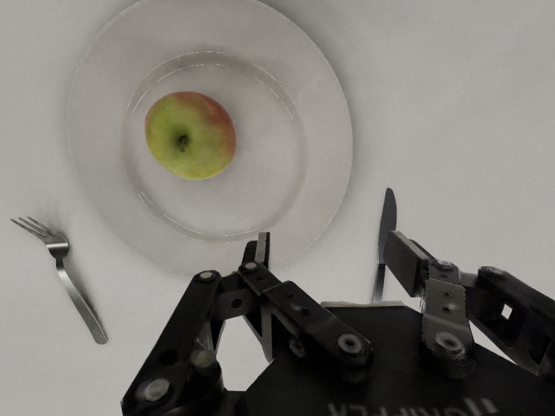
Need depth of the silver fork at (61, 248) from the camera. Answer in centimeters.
28.7 centimeters
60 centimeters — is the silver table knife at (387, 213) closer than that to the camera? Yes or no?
Yes
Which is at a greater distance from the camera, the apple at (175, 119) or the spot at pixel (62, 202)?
The spot at pixel (62, 202)
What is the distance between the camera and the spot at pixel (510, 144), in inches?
9.9 inches
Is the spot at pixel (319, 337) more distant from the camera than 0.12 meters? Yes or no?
No
